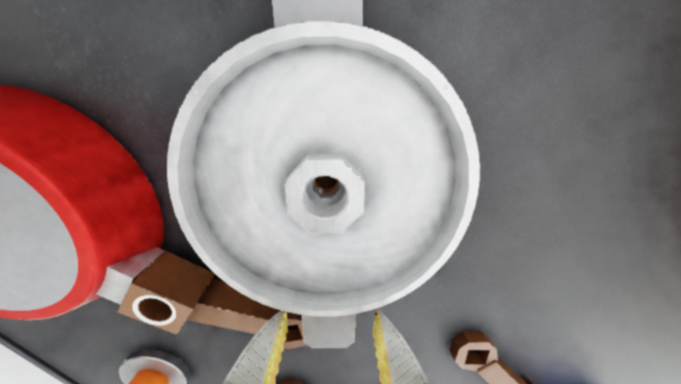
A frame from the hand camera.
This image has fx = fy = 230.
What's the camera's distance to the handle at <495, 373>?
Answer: About 7.4 inches.
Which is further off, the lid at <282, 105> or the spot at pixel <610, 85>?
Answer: The spot at pixel <610, 85>.
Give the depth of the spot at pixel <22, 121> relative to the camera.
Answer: About 4.0 inches.
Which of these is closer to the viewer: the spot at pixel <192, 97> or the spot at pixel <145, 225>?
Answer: The spot at pixel <192, 97>.
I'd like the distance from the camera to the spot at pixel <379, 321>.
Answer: About 4.6 inches.
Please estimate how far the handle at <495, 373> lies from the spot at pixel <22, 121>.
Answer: About 13.4 inches.
